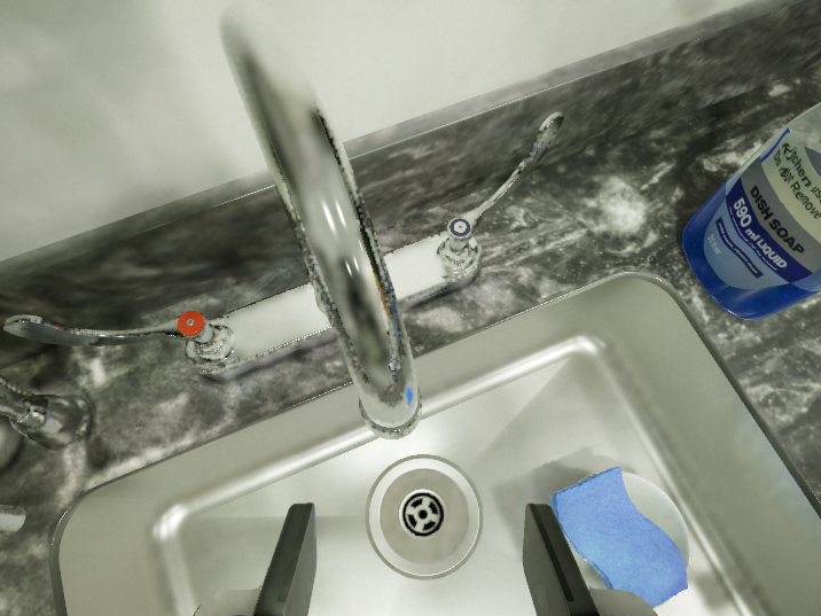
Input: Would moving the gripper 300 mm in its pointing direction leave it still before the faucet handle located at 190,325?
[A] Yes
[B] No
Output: B
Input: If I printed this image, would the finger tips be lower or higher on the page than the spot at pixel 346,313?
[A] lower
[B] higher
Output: A
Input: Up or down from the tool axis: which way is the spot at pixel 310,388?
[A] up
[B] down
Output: B
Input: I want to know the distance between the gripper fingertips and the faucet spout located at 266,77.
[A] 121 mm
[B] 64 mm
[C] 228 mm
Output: A
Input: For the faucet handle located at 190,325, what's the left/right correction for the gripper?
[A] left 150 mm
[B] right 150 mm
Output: A
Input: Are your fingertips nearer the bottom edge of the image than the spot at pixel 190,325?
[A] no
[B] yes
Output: B
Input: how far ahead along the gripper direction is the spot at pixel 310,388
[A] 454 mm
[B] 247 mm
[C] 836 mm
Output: B
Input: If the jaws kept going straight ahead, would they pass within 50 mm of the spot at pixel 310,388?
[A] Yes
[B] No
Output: B
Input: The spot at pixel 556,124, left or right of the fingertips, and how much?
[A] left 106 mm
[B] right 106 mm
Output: B
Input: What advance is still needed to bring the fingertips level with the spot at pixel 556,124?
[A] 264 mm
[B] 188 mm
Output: A
